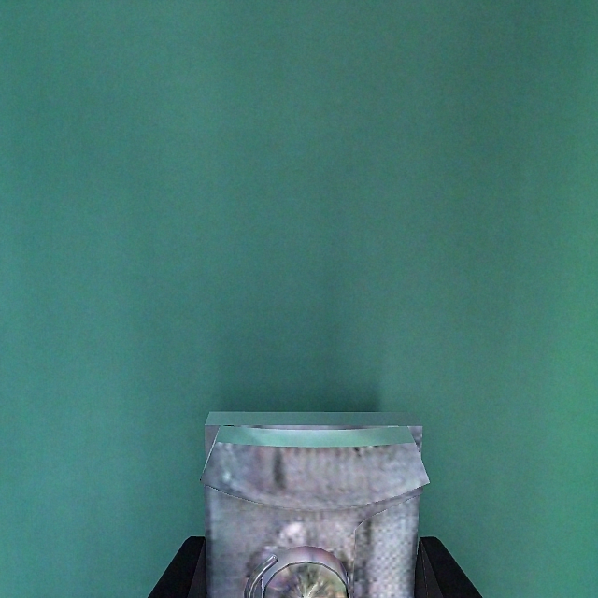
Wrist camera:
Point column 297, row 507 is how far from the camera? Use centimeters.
Somewhere near 10.2 cm.
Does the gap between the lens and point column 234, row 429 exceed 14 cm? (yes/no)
No.
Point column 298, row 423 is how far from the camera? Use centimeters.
It's roughly 10.8 cm from the lens.
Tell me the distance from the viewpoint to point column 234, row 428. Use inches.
The depth is 4.2 in.
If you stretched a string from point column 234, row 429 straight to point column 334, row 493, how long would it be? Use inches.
Roughly 0.8 in.
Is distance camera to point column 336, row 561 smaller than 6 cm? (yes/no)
No.
